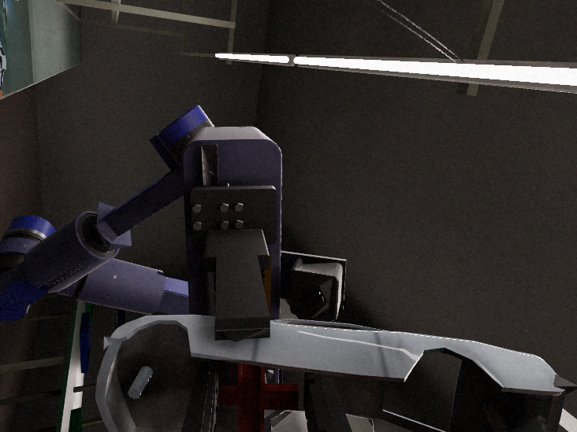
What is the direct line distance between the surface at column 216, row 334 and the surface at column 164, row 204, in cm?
29.9 cm.
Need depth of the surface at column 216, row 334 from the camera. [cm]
10.8 cm.
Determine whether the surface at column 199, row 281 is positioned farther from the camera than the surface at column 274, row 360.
Yes.
